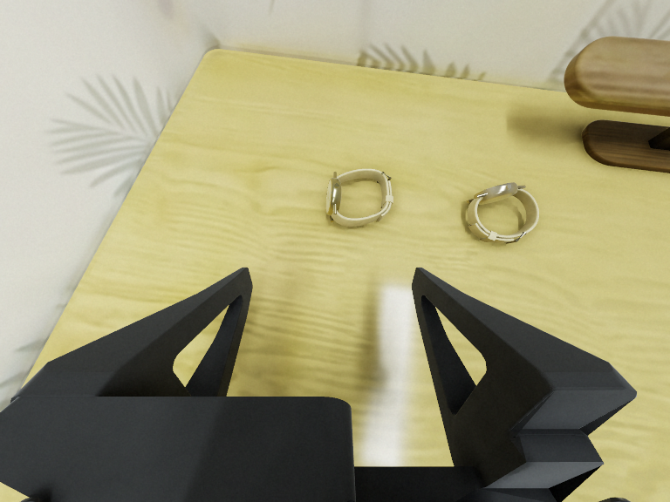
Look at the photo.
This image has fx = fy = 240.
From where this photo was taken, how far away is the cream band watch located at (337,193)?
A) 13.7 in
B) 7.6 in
B) 7.6 in
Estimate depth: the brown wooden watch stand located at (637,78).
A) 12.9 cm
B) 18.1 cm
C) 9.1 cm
B) 18.1 cm
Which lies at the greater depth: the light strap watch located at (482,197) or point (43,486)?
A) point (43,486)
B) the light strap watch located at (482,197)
B) the light strap watch located at (482,197)
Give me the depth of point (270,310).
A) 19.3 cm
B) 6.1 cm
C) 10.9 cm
A) 19.3 cm
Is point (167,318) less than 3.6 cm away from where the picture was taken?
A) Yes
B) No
B) No
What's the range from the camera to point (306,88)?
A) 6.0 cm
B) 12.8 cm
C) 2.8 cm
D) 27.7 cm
D) 27.7 cm
